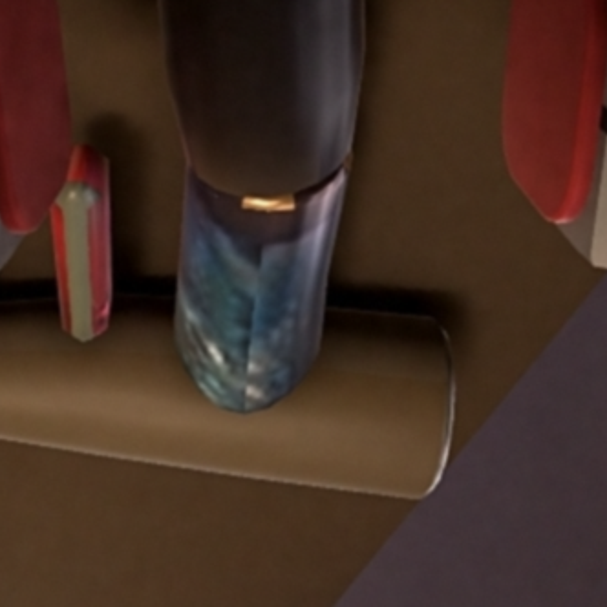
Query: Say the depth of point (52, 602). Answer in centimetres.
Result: Approximately 42.6 cm.
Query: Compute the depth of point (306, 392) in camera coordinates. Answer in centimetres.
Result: The depth is 23.7 cm.
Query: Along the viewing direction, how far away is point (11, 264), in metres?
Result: Close to 0.254 m.
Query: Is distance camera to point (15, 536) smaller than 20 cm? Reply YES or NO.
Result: NO
